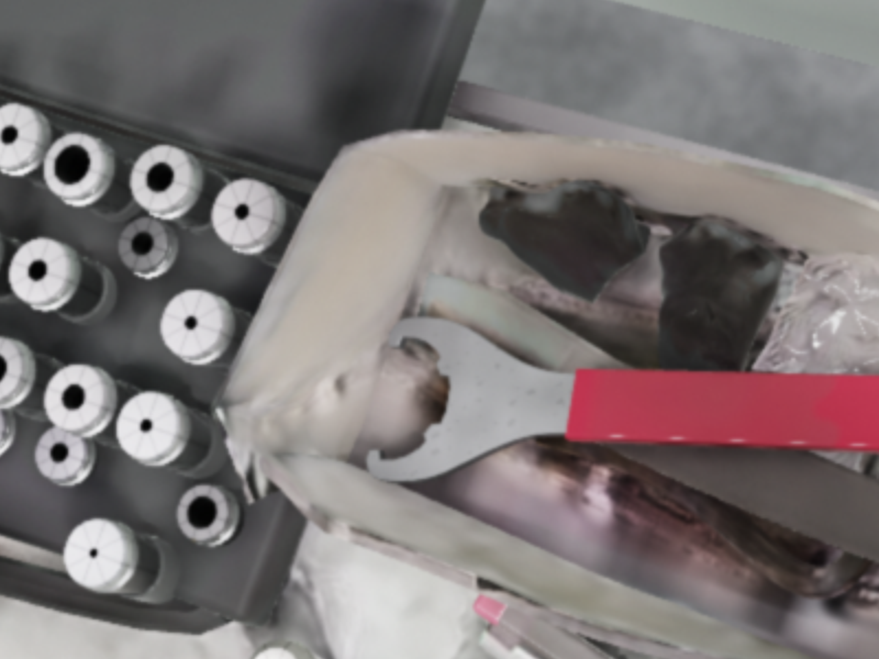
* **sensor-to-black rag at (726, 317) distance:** 114 cm.
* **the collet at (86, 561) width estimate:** 4 cm.
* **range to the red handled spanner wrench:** 109 cm.
